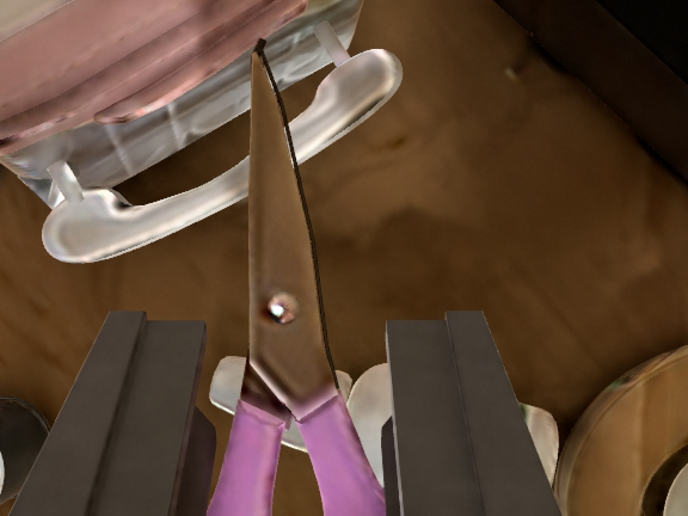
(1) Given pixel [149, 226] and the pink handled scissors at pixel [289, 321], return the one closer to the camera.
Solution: The pink handled scissors at pixel [289, 321].
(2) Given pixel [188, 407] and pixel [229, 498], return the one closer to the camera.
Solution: Pixel [188, 407].
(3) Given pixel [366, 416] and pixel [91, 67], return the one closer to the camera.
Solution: Pixel [91, 67].
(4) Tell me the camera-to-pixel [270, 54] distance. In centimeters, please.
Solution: 18.6cm.
